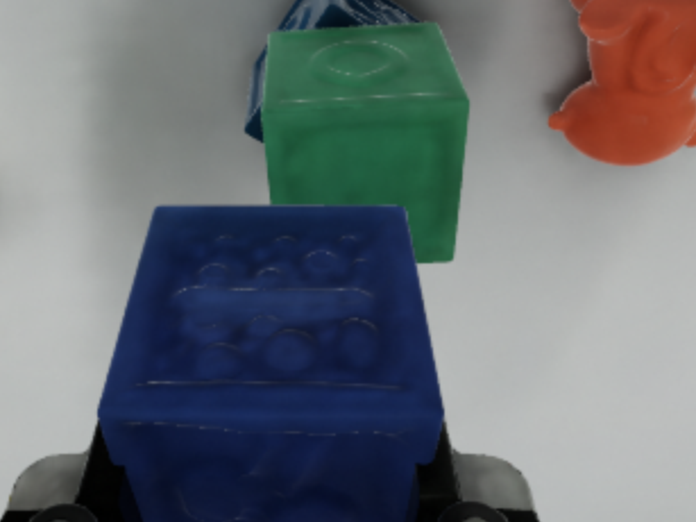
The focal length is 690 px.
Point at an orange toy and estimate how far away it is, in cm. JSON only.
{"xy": [647, 76], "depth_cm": 24.4}
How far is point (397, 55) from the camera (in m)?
0.20
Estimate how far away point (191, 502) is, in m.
0.12
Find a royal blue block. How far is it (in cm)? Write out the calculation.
Pixel: (302, 321)
Opposite edges: (102, 391), (439, 391)
Apparent span = 439 - 102 = 337 px
Actual span ≈ 5.3 cm
Depth = focal length × actual span / apparent span = 690 × 5.3 / 337 = 10.9 cm
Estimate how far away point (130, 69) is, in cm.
28.3
